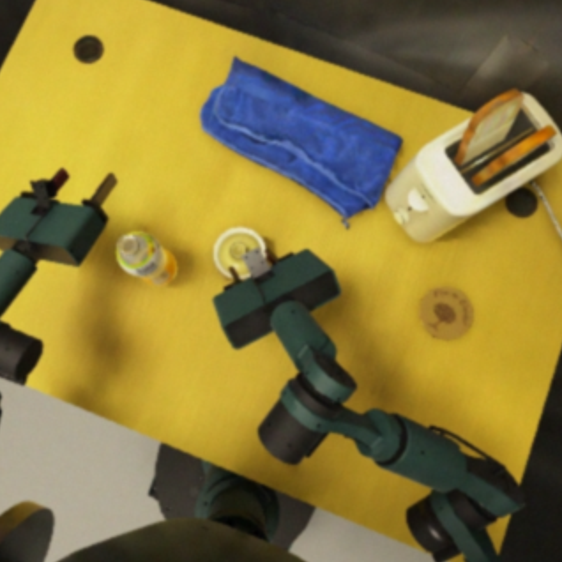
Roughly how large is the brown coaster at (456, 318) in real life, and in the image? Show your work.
Physical span ≈ 9.9 cm
Opposite edges: (446, 286), (446, 341)
Span in pixels = 341 - 286 = 55 px
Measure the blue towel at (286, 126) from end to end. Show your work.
Physical span ≈ 34.9 cm
Opposite edges: (222, 84), (383, 189)
Span in pixels = sqrt((383 - 222)^2 + (189 - 84)^2) = 192 px
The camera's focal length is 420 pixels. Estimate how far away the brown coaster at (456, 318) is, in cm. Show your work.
Distance from the camera = focal length * physical span / span in pixels = 420 * 9.9 / 55 = 75.6 cm
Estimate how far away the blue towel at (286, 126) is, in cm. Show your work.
Distance from the camera = focal length * physical span / span in pixels = 420 * 34.9 / 192 = 76.3 cm
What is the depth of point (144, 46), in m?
0.829
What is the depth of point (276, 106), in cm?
76.4
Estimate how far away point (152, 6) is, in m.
0.839
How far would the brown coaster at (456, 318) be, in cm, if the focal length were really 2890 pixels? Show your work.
Distance from the camera = focal length * physical span / span in pixels = 2890 * 9.9 / 55 = 520.2 cm
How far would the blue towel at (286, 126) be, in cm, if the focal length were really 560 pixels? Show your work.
Distance from the camera = focal length * physical span / span in pixels = 560 * 34.9 / 192 = 101.8 cm
